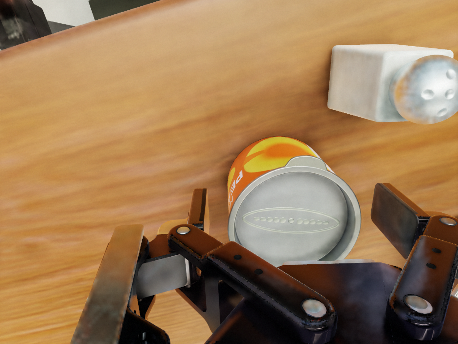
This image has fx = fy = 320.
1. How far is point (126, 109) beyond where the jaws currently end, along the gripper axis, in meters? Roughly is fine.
0.03 m
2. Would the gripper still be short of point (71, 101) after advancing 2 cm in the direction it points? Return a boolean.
True
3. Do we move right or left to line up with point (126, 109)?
Left
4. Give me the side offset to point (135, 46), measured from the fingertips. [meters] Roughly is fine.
Left by 0.08 m
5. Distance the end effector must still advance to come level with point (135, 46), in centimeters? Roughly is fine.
3 cm
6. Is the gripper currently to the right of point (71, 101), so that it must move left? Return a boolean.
True
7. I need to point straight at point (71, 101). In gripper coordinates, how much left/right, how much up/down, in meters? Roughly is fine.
Left by 0.12 m, up by 0.05 m
